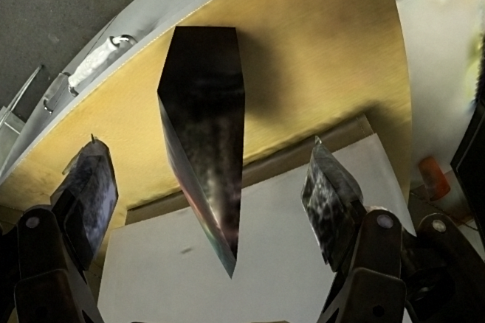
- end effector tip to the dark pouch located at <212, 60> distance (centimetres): 6.6
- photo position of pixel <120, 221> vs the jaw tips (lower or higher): lower
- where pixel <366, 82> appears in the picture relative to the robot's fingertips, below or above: above
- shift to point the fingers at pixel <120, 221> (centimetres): left by 17.0; down by 29.9
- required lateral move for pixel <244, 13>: right
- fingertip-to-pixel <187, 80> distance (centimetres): 4.7
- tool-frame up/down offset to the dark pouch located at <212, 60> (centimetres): up by 3.0
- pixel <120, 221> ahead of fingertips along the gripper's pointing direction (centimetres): 24.5
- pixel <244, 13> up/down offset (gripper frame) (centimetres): up by 5.8
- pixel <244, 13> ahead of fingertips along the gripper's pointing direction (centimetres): 9.9
